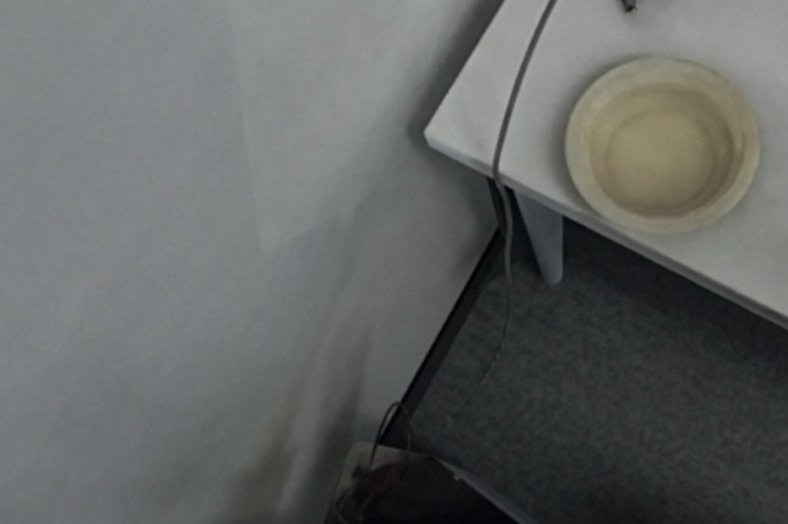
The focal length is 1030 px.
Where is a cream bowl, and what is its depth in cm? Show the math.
Pixel: (694, 126)
Opposite edges: (564, 146), (760, 146)
Apparent size = 760 - 564 = 196 px
Real size ≈ 15.9 cm
Distance = focal length · real size / apparent size = 1030 · 15.9 / 196 = 83.6 cm
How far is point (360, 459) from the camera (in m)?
1.154
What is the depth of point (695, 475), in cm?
150.0
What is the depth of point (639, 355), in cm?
156.6
